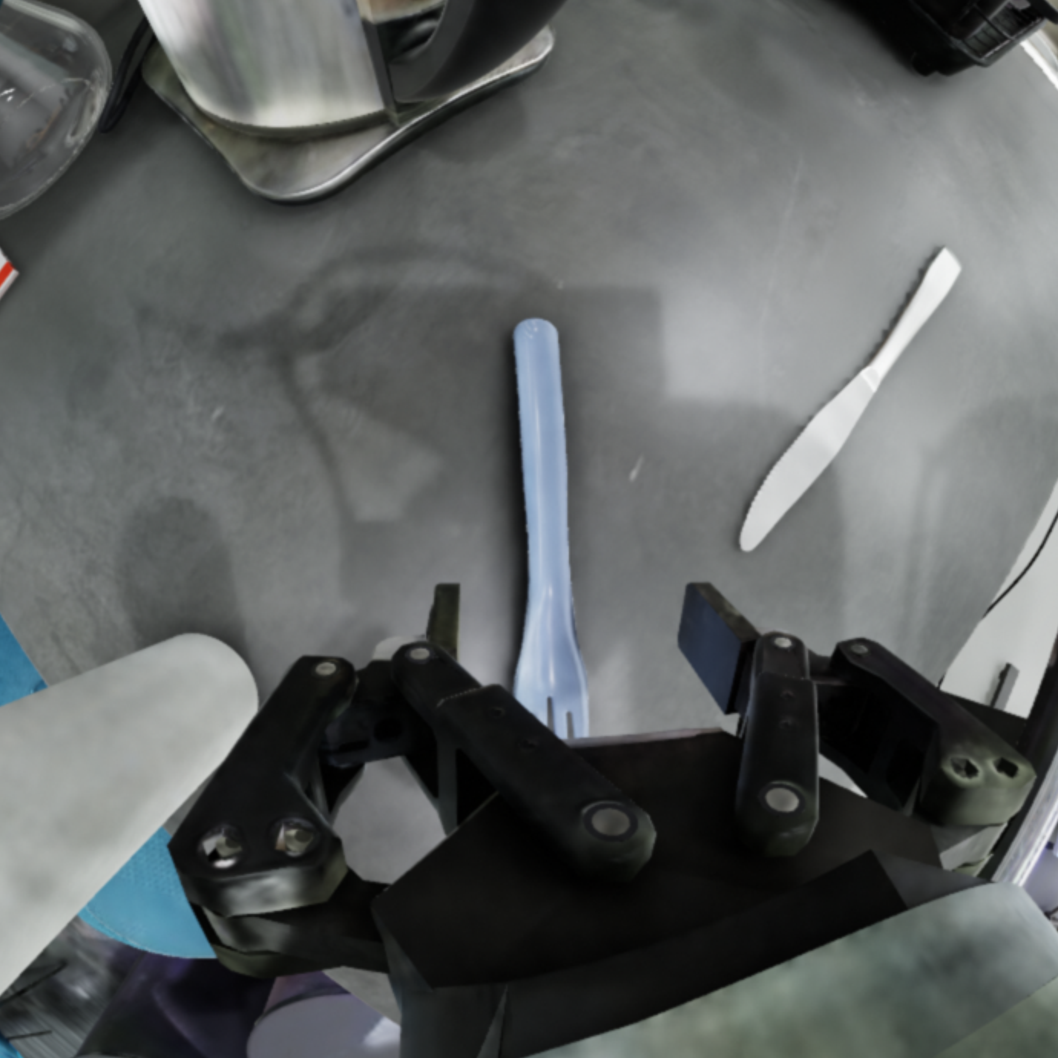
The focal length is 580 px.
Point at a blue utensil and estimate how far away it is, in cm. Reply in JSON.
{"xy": [560, 663], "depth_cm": 21.1}
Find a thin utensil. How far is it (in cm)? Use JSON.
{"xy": [844, 407], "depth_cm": 21.3}
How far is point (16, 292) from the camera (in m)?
0.21
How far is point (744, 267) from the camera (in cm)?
21.7
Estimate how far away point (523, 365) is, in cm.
21.1
